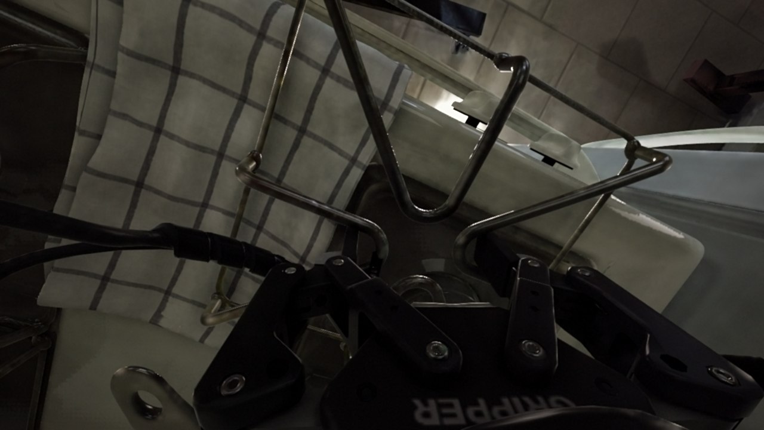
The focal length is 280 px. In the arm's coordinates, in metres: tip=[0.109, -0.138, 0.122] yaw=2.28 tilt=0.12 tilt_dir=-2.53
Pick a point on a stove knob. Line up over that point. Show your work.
Stove knob: pixel (561, 152)
Going straight down, the gripper lands at: (401, 210)
Gap right in the image ~ 0.148 m
Gap up in the image ~ 0.051 m
Image right, in the arm's axes = (cos(yaw), sin(yaw)) = (cos(2.28), sin(2.28)) = (-0.651, 0.759)
Image up, in the arm's axes = (-sin(yaw), cos(yaw)) = (-0.759, -0.651)
Move = gap right * image right + gap up * image up = 0.148 * (-0.651, 0.759) + 0.051 * (-0.759, -0.651) = (-0.135, 0.079) m
Target = tip + move = (0.109, -0.138) + (-0.135, 0.079) = (-0.026, -0.059) m
Length of the move = sqrt((-0.135)**2 + 0.079**2) = 0.156 m
Lined up before moving (within 0.02 m)? 0.156 >= 0.02, so no
